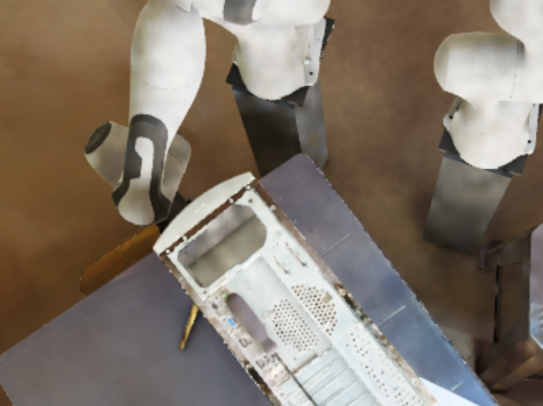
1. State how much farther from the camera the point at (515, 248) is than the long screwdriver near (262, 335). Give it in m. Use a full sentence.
The point at (515, 248) sits deeper in the scene than the long screwdriver near (262, 335), by 0.88 metres.
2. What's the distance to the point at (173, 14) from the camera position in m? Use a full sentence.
The distance from the camera to the point at (173, 14) is 1.33 metres.
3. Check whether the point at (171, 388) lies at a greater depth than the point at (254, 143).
nope
